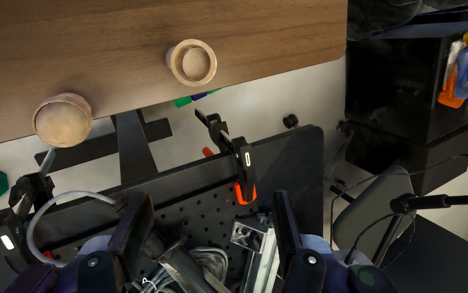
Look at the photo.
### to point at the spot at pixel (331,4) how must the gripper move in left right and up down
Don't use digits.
Right: one hundred fifty-four millimetres; up: eighty-six millimetres

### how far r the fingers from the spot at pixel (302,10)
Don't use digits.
Three hundred twenty-seven millimetres

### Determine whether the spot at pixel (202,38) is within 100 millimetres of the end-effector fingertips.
No

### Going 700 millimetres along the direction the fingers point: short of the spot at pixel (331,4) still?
No

